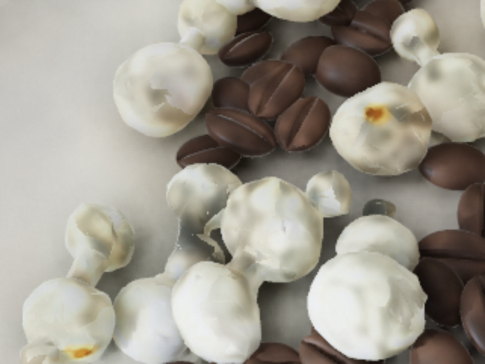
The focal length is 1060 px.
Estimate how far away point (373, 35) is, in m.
0.173
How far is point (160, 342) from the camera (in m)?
0.141
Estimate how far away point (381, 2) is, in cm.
17.5
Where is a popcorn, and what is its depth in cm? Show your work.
Pixel: (451, 79)
Edges: (420, 99), (481, 59)
Size in pixels = sqrt((481 - 420)^2 + (99 - 59)^2) = 73 px
True size ≈ 1.1 cm
Distance from the camera = focal length * true size / size in pixels = 1060 * 1.1 / 73 = 16.0 cm
